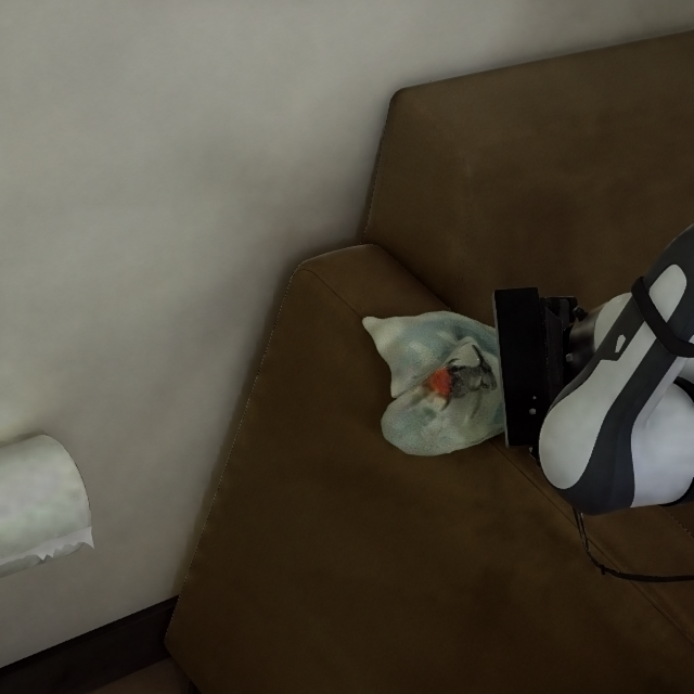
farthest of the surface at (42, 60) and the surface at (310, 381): The surface at (310, 381).
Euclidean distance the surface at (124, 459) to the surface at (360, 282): 34 centimeters.
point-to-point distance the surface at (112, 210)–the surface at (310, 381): 31 centimeters.
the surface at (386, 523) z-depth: 176 centimeters.
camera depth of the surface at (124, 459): 188 centimeters.
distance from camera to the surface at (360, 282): 175 centimeters.
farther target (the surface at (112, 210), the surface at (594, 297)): The surface at (594, 297).
